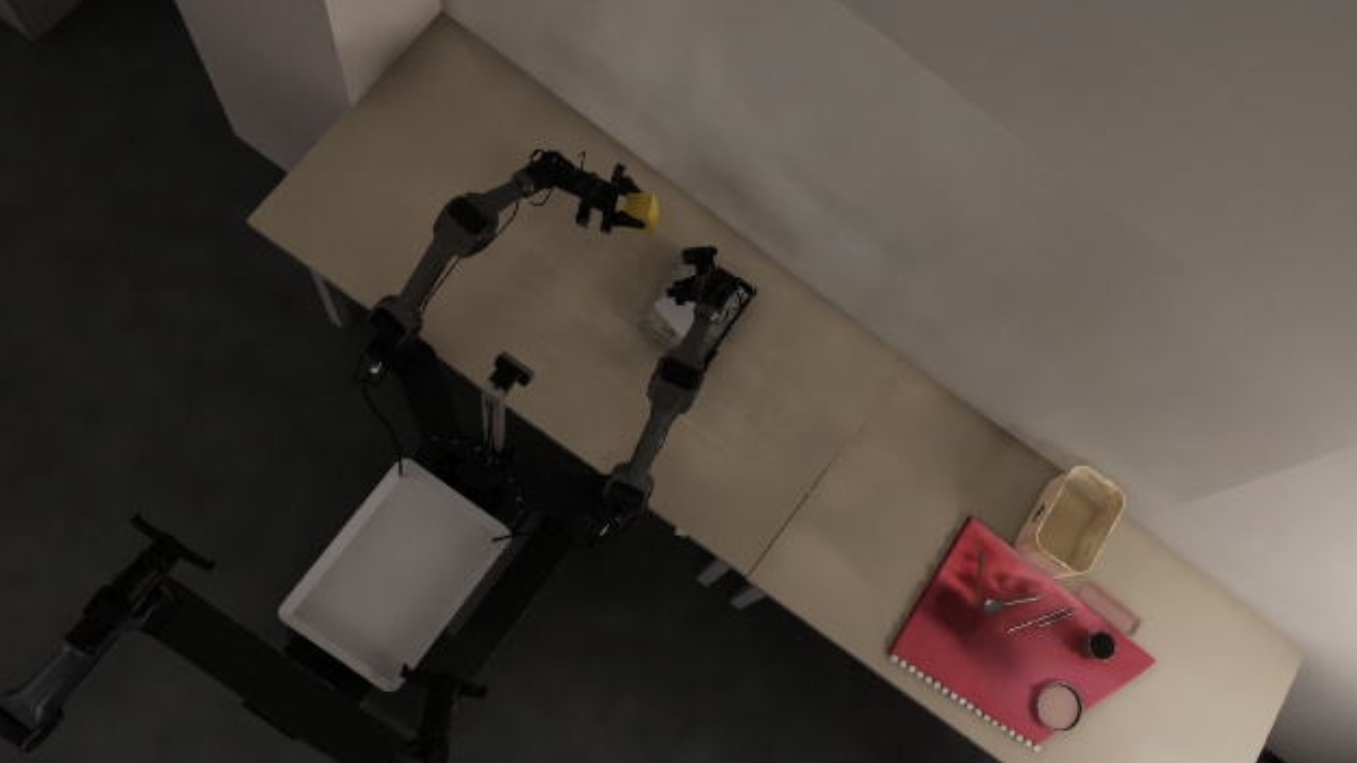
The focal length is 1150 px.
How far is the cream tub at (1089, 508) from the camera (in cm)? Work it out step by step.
Physical span ~ 26.5 cm
Edge pixels: (1043, 571), (1098, 475)
Span in the image = sqrt((1098 - 1043)**2 + (571 - 475)**2) = 111 px
Depth = focal length * physical span / span in the image = 1150 * 26.5 / 111 = 274.5 cm
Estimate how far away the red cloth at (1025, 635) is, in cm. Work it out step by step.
Physical span ~ 38.2 cm
Edge pixels: (970, 708), (1063, 587)
Span in the image = sqrt((1063 - 970)**2 + (708 - 587)**2) = 153 px
Depth = focal length * physical span / span in the image = 1150 * 38.2 / 153 = 287.1 cm
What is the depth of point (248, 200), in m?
3.308
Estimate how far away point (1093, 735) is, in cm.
277.1
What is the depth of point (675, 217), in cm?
277.1
